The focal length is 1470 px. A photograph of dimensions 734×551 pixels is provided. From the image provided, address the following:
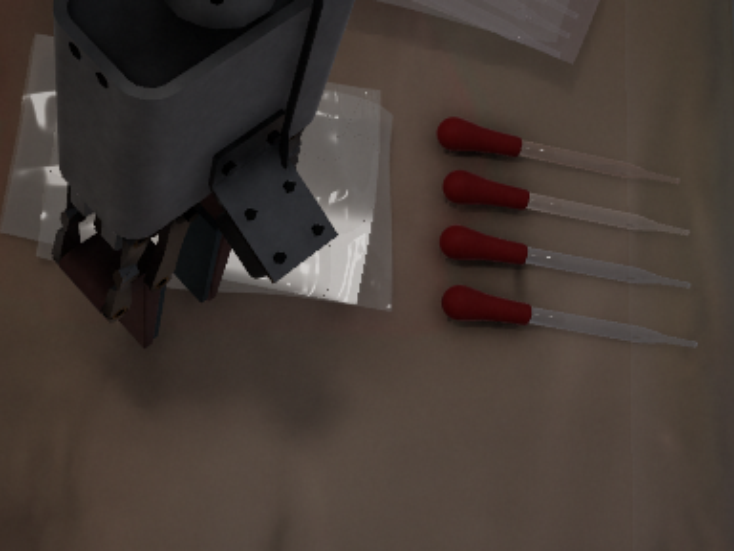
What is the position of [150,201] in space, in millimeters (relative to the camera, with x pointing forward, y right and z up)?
(423, -63, 21)

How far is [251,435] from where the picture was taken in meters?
0.58

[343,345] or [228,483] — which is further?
[343,345]

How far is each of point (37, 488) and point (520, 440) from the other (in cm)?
19.8

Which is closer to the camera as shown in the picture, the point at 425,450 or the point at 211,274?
the point at 211,274

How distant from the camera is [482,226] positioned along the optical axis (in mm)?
651

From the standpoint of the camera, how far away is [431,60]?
26.88 inches

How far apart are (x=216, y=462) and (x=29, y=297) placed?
10.0 cm

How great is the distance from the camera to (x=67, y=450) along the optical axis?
564 millimetres

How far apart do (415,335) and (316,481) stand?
7.9 cm

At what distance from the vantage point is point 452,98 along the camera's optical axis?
676mm

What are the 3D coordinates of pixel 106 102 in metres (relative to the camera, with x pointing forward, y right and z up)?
(0.384, -0.068, 0.045)

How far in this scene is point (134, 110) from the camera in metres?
0.38

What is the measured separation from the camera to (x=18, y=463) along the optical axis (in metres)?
0.56

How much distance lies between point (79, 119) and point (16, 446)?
0.20 m

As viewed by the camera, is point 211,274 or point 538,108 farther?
point 538,108

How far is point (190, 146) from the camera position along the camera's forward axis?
1.348ft

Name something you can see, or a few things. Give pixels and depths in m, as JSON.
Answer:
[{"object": "translucent plastic bag", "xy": [570, 50], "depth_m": 0.672}, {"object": "red dropper", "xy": [465, 186], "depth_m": 0.641}]
